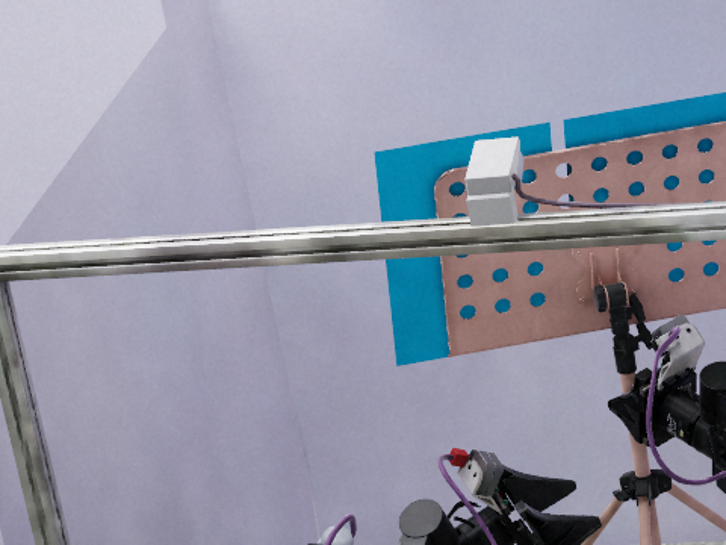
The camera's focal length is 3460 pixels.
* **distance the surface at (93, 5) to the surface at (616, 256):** 0.88 metres
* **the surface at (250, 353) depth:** 4.66 metres
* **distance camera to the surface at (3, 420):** 3.80 metres
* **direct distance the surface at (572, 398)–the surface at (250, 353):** 0.45 metres
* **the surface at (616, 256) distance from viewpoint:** 4.15 metres
